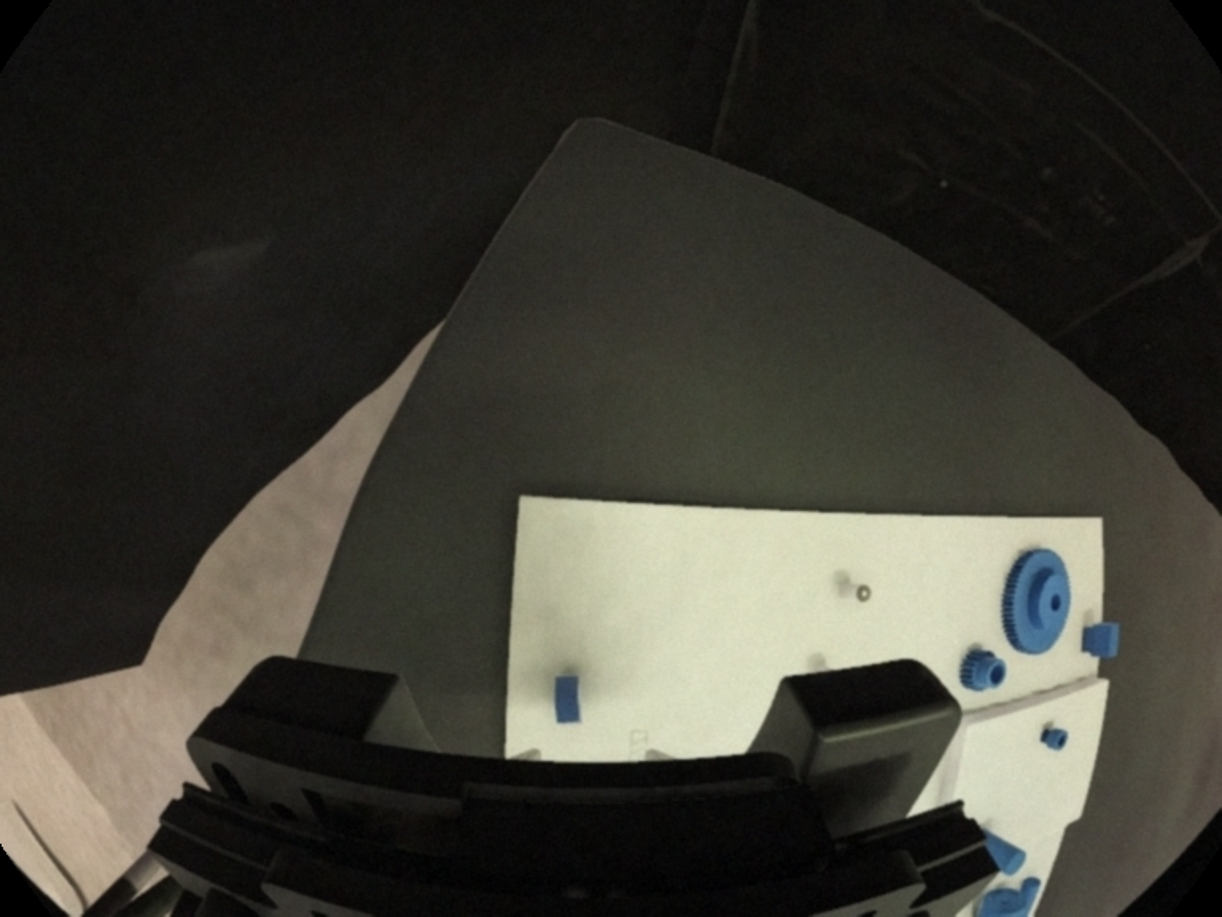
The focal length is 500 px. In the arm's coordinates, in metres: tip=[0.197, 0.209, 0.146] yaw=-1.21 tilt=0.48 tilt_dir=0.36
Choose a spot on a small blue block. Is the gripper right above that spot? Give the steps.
Small blue block: pixel (567, 691)
Where the gripper would land: (593, 708)
Gap right in the picture ≈ -0.011 m
Gap up in the picture ≈ 0.014 m
Picture right, in the arm's axes = (cos(yaw), sin(yaw)) = (cos(-1.21), sin(-1.21)) = (0.353, -0.936)
Picture up, in the arm's axes = (-sin(yaw), cos(yaw)) = (0.936, 0.353)
Move = gap right × picture right + gap up × picture up = -0.011 × (0.353, -0.936) + 0.014 × (0.936, 0.353) = (0.009, 0.015) m
Target = tip + move = (0.197, 0.209) + (0.009, 0.015) = (0.206, 0.224) m
Distance to move = √(0.009² + 0.015²) = 0.017 m
Lined up (within 0.02 m)? 0.017 < 0.02, so yes
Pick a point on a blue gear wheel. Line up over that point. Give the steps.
Blue gear wheel: pixel (1036, 588)
Where the gripper would land: (593, 708)
Gap right in the picture ≈ 0.244 m
Gap up in the picture ≈ 0.037 m
Picture right, in the arm's axes = (cos(yaw), sin(yaw)) = (cos(-1.21), sin(-1.21)) = (0.353, -0.936)
Picture up, in the arm's axes = (-sin(yaw), cos(yaw)) = (0.936, 0.353)
Move = gap right × picture right + gap up × picture up = 0.244 × (0.353, -0.936) + 0.037 × (0.936, 0.353) = (0.121, -0.215) m
Target = tip + move = (0.197, 0.209) + (0.121, -0.215) = (0.318, -0.006) m
Distance to move = √(0.121² + (-0.215)²) = 0.247 m
Lined up to begin with (within 0.02 m)? 0.247 ≥ 0.02, so no
